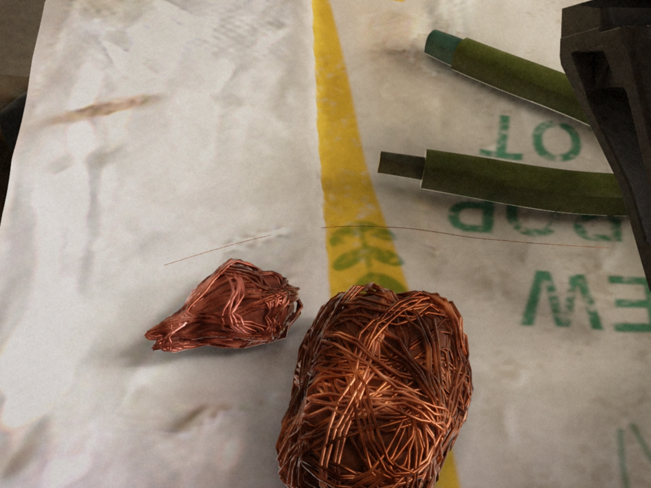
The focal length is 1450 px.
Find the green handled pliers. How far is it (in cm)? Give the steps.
Pixel: (556, 183)
Opposite edges: (501, 203), (506, 161)
Span in pixels = √((506 − 501)² + (203 − 161)²) = 42 px
Physical span ≈ 1.4 cm
Depth = focal length × physical span ÷ span in pixels = 1450 × 1.4 ÷ 42 = 48.3 cm
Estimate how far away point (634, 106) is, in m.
0.379
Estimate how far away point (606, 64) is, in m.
0.410
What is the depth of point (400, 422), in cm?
34.1
